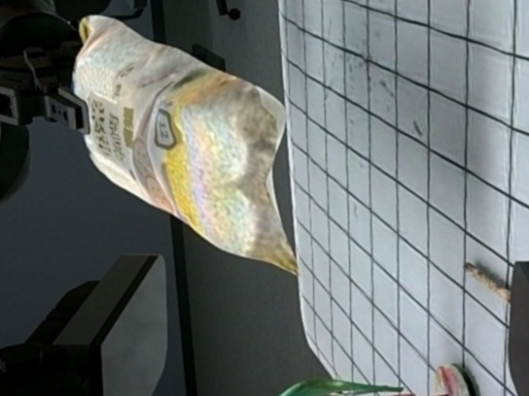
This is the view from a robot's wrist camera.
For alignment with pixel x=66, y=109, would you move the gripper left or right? left
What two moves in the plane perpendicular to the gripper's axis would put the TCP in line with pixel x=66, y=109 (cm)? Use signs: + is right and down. (-17.6, 4.0)
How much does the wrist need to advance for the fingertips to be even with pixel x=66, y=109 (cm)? 37.9
